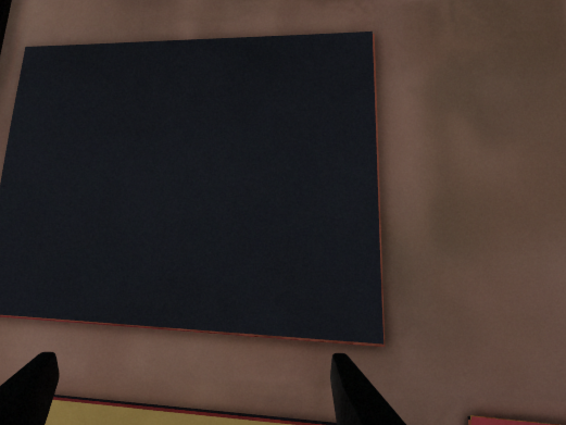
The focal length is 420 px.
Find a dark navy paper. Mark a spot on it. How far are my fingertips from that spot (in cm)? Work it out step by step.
Where the fingertips would meet: pixel (195, 367), depth ≈ 12.6 cm
Dark navy paper: pixel (215, 166), depth ≈ 32.7 cm
Ahead = object depth - fingertip depth = 32.7 - 12.6 = 20.1 cm
Right of the fingertips ≈ -0.6 cm
Down from the fingertips ≈ -5.3 cm
Total distance = √(ahead² + right² + down²) = √(20.1² + (-0.6)² + (-5.3)²) = 20.8 cm
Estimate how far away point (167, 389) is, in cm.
29.8
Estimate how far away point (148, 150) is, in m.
0.340
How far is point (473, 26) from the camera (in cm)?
32.7
